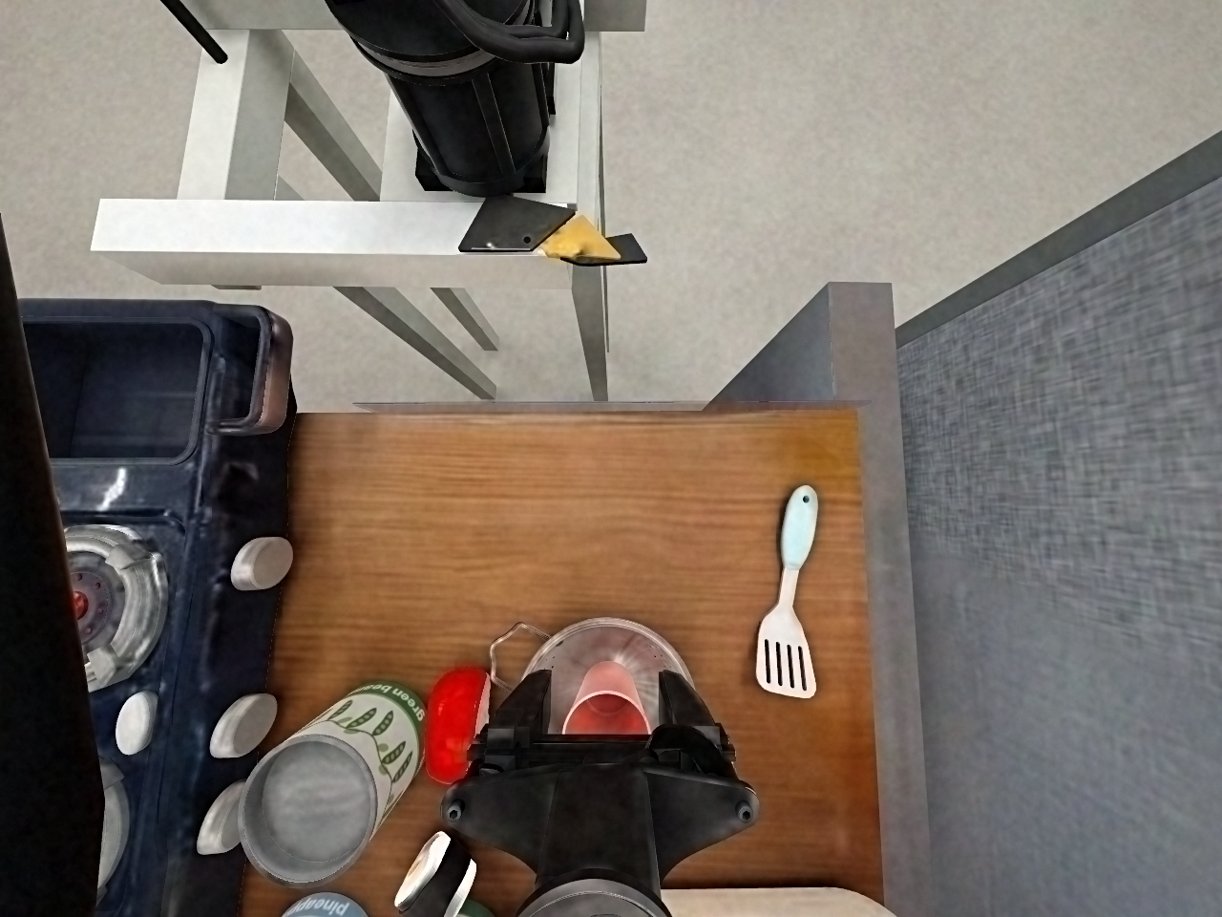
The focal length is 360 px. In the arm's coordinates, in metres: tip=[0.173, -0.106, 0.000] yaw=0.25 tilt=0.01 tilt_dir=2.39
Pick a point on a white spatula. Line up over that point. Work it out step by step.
White spatula: at (790, 628)
Where the gripper would land: (605, 673)
Gap right in the picture ~ 0.116 m
Gap up in the picture ~ 0.017 m
Picture right, in the arm's axes = (cos(yaw), sin(yaw)) = (cos(0.25), sin(0.25)) = (0.969, 0.247)
Picture up, in the arm's axes = (-sin(yaw), cos(yaw)) = (-0.247, 0.969)
Move = gap right * picture right + gap up * picture up = 0.116 * (0.969, 0.247) + 0.017 * (-0.247, 0.969) = (0.108, 0.045) m
Target = tip + move = (0.173, -0.106) + (0.108, 0.045) = (0.281, -0.061) m
Distance to move = sqrt(0.108**2 + 0.045**2) = 0.117 m
Lined up before the move (within 0.02 m)? 0.117 >= 0.02, so no
